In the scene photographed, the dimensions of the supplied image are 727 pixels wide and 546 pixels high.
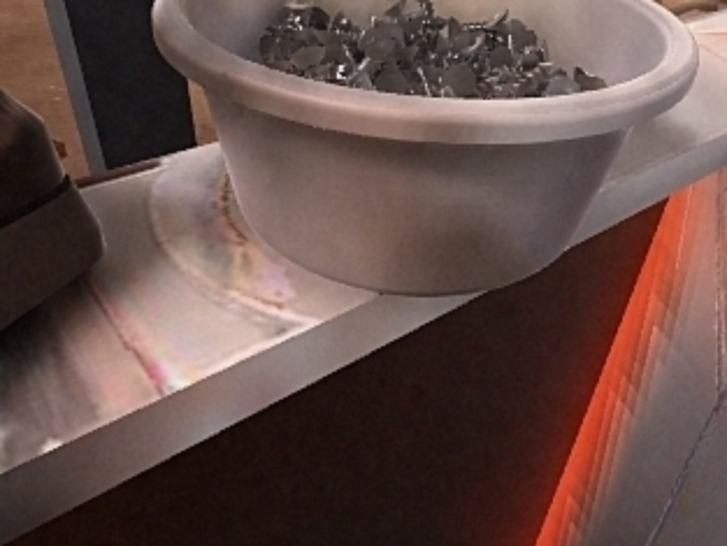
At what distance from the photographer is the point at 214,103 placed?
4.91 inches

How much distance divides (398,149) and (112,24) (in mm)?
677

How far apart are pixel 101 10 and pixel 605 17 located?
64.1cm

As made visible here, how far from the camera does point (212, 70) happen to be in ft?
0.341

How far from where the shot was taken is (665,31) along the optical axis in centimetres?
13.0

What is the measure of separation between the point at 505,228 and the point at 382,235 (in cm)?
2.4

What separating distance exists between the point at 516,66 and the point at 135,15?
0.641m

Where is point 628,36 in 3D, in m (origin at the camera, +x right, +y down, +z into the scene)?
(0.064, -0.058, 0.147)

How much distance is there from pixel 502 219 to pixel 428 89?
1.86 inches

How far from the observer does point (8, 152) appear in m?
0.116

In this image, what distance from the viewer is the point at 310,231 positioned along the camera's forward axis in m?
0.127

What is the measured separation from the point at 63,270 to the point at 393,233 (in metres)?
0.066

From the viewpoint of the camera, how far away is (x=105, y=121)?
0.729m

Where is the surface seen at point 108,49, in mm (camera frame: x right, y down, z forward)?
(-273, -244, 686)

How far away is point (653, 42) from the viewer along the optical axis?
0.135m

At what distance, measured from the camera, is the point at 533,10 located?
0.172 m

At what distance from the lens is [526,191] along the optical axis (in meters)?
0.114

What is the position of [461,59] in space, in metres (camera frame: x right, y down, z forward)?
(0.027, -0.058, 0.166)
